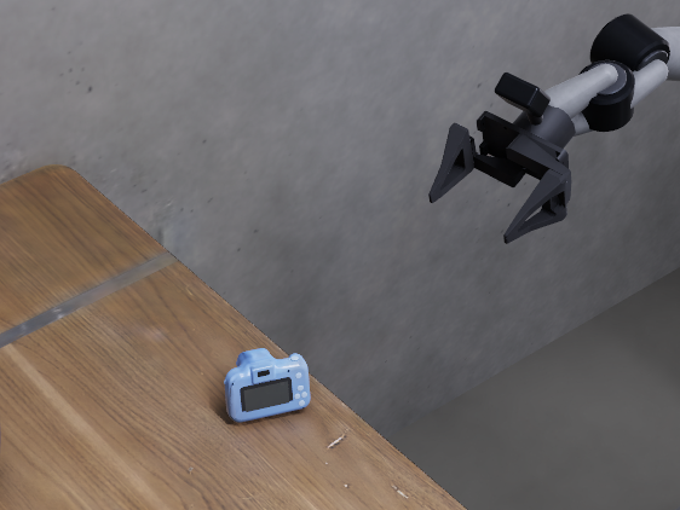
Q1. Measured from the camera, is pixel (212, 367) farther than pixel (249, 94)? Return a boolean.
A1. false

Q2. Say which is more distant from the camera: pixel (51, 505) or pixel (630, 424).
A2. pixel (630, 424)

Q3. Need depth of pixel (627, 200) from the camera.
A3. roughly 2.65 m

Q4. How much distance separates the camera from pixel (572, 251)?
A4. roughly 2.62 m

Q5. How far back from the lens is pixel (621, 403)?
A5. roughly 2.64 m

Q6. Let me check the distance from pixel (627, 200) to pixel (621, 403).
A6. roughly 0.37 m

